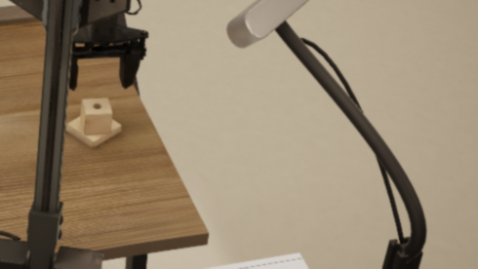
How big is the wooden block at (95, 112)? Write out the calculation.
True span ≈ 4.0 cm
Edges: (95, 98), (97, 134)
Span in pixels = √((97 − 95)² + (134 − 98)²) = 36 px
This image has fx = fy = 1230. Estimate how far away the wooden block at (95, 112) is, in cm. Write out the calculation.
Depth = focal length × true span / span in pixels = 1230 × 4.0 / 36 = 136.7 cm
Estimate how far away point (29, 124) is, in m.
1.39
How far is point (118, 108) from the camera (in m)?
1.43
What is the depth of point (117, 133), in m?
1.39
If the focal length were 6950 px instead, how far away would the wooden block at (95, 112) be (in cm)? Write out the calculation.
Depth = focal length × true span / span in pixels = 6950 × 4.0 / 36 = 772.2 cm
